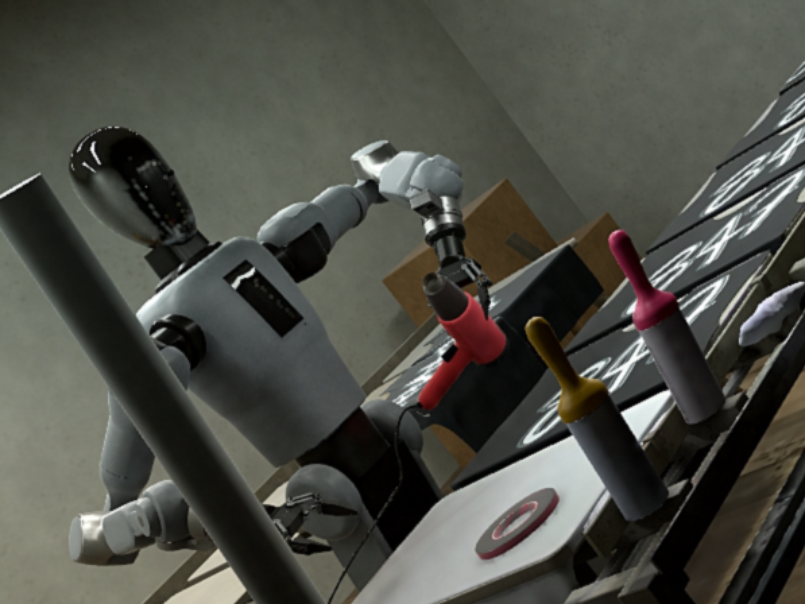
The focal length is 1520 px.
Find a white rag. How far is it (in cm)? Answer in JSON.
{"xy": [784, 306], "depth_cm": 223.0}
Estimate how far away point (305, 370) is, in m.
2.629
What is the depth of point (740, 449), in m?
2.021
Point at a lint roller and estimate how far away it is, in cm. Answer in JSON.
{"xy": [620, 456], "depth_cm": 188.2}
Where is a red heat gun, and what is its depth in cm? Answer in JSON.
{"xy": [482, 344], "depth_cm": 265.0}
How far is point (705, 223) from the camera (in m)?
3.133
